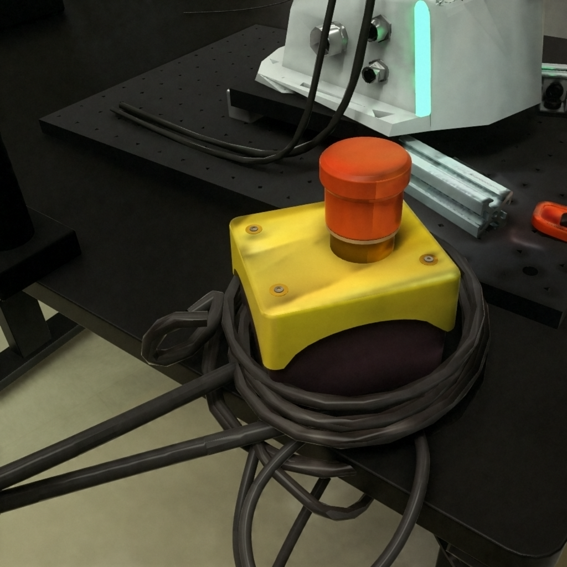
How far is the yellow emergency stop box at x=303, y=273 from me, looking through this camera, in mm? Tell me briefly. Around 281 millimeters.
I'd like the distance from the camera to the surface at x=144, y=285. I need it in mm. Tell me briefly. 385 millimeters.
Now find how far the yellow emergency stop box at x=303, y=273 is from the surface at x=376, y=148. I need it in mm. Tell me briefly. I'd say 63 millimeters.
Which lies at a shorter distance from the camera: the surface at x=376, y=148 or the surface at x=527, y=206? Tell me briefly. Pretty sure it's the surface at x=376, y=148.
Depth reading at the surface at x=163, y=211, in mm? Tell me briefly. About 450 millimeters from the camera.
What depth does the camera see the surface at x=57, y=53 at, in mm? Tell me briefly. Around 728 millimeters.
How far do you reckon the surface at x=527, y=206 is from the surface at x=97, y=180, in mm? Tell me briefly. 316 millimeters
